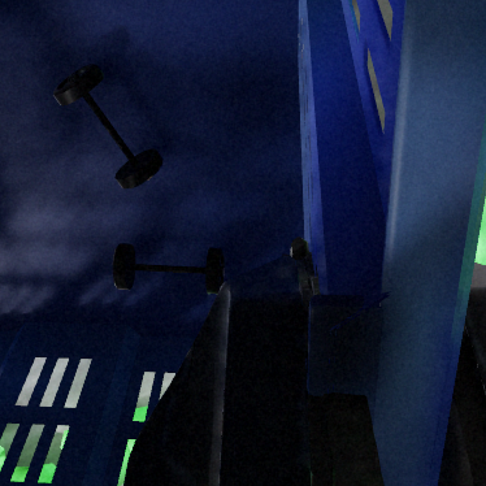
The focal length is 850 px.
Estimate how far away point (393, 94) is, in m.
0.060
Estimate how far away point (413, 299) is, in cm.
5.8
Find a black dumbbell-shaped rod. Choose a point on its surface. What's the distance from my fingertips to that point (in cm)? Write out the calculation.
Where the fingertips would meet: pixel (353, 263), depth: about 10.6 cm
Black dumbbell-shaped rod: pixel (121, 272), depth: about 22.0 cm
Ahead = object depth - fingertip depth = 22.0 - 10.6 = 11.4 cm
Right of the fingertips: about -5.3 cm
Down from the fingertips: about -0.6 cm
Total distance = sqrt(ahead^2 + right^2 + down^2) = sqrt(11.4^2 + (-5.3)^2 + (-0.6)^2) = 12.6 cm
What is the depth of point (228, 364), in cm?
6.7
